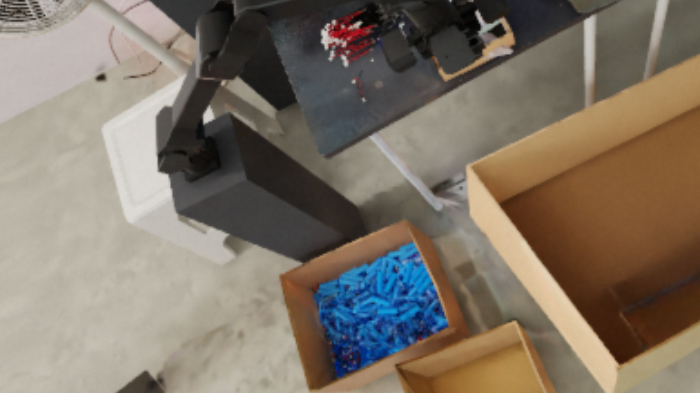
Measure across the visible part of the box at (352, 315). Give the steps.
Physical size ≈ 37.8 cm
Endpoints: (295, 340), (445, 276)
Apparent size = √((445 − 295)² + (340 − 276)²) = 163 px
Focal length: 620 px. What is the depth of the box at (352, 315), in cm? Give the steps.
Distance from the camera = focal length × physical size / apparent size = 620 × 37.8 / 163 = 143.8 cm
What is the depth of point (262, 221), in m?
1.225
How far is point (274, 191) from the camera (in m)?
1.153
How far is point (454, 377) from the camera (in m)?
1.467
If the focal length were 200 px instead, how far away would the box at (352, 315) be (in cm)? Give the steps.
Distance from the camera = focal length × physical size / apparent size = 200 × 37.8 / 163 = 46.4 cm
